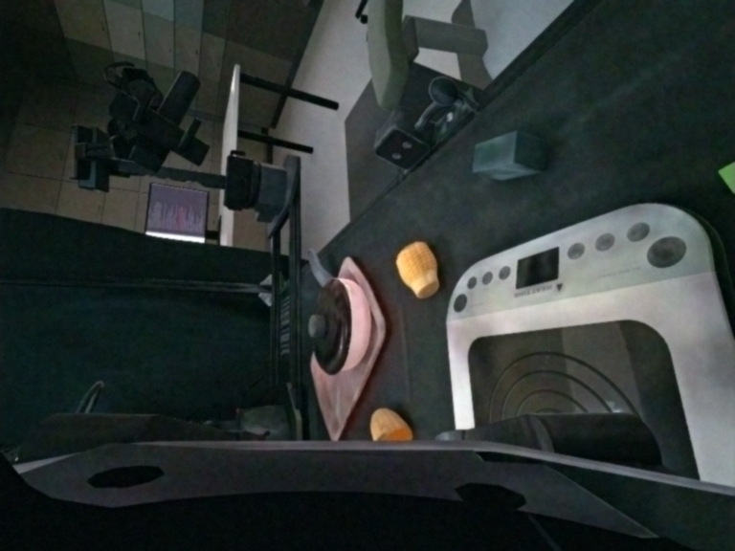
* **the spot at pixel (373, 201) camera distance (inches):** 18.0
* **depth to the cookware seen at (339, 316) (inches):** 16.1
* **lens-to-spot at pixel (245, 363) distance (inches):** 33.3
